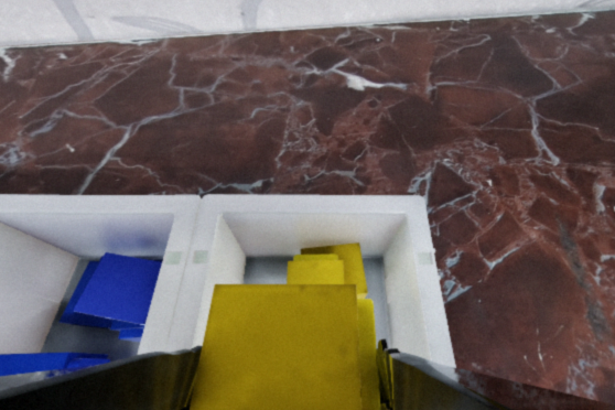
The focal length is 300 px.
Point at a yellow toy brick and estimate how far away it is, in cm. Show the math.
Location: (249, 366)
Opposite edges: (199, 359), (376, 359)
Size in pixels = 376 - 199 = 177 px
Actual size ≈ 4.3 cm
Depth = focal length * actual size / size in pixels = 300 * 4.3 / 177 = 7.3 cm
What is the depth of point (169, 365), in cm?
6.0
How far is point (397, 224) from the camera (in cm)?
17.2
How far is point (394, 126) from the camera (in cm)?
29.6
